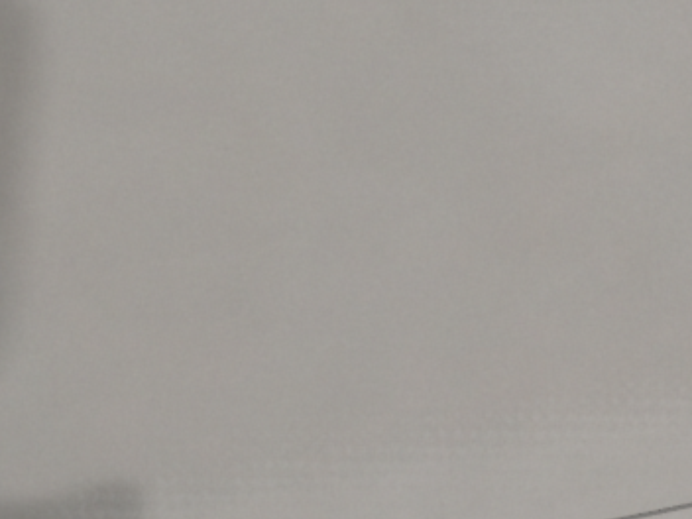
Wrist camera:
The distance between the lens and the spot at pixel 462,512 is 9.5 in.
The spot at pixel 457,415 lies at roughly 8.9 in from the camera.
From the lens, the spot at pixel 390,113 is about 7.3 in away.
